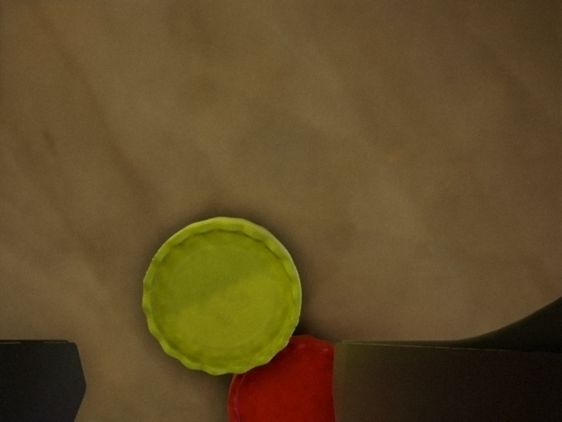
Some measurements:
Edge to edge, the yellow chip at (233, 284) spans three centimetres.
